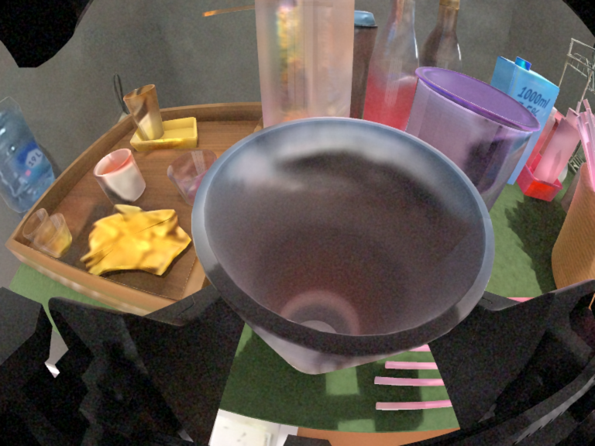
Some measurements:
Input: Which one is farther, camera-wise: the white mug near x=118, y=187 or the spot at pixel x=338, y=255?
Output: white mug near x=118, y=187
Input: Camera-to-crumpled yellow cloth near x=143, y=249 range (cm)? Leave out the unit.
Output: 23.1
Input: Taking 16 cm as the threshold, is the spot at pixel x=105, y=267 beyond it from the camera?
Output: yes
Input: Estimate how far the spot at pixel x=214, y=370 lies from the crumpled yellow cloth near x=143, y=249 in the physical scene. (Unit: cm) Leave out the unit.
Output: 21.4
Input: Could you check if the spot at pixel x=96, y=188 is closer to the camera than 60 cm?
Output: yes
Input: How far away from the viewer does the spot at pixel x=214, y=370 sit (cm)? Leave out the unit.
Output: 6.6
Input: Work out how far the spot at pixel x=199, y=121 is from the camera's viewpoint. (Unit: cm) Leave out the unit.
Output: 45.4
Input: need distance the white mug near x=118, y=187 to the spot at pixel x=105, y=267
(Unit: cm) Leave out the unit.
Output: 11.7
